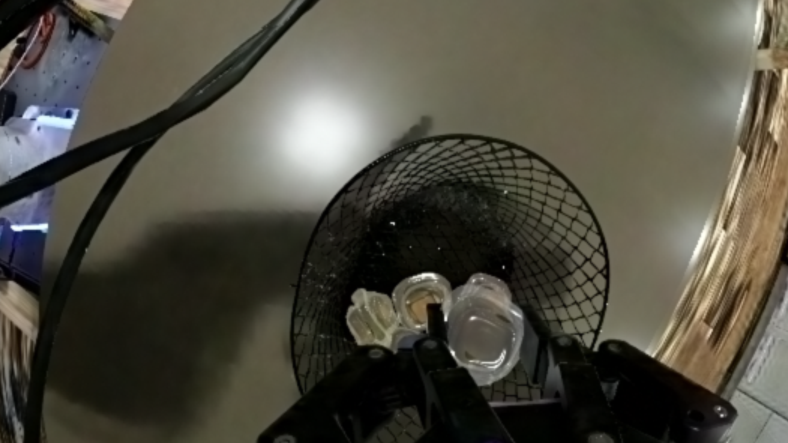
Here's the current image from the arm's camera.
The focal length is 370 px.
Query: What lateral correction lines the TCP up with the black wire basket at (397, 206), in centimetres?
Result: left by 4.4 centimetres
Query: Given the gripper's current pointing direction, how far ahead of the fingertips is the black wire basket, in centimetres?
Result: about 11.9 centimetres
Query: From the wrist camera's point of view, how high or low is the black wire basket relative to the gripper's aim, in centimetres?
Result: up by 3.9 centimetres
